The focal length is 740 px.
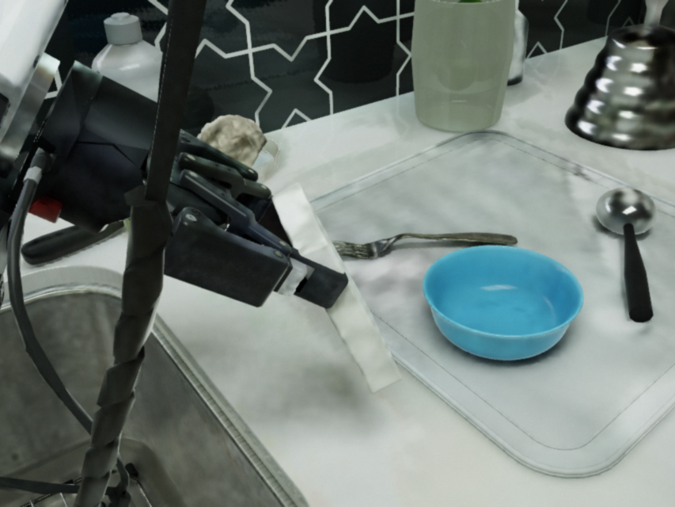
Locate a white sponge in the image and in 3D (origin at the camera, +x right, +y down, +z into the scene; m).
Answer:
(359, 337), at (0.013, 0.048, 0.419)

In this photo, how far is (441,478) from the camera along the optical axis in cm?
45.2

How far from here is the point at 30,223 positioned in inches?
29.16

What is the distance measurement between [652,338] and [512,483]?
18.4 cm

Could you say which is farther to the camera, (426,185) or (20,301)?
(426,185)

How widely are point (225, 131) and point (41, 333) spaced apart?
273 millimetres

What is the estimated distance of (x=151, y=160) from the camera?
0.523 ft

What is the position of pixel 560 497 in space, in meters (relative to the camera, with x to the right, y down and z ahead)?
(0.133, 0.145, 0.437)

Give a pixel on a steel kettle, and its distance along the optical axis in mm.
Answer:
[629, 71], 818 mm

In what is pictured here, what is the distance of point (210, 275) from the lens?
341mm

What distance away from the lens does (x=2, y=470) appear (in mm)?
718

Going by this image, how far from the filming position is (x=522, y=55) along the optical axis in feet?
3.288

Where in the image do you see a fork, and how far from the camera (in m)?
[383,246], 0.661 m

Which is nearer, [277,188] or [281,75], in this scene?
[277,188]

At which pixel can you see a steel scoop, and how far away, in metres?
(619, 214), 0.654 metres

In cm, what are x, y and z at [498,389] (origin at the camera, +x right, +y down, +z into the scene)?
(11.2, 9.5, 51.2)

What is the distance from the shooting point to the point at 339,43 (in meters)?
0.914

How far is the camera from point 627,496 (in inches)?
17.16

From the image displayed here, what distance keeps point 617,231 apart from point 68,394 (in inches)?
20.59

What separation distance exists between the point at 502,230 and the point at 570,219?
70 mm
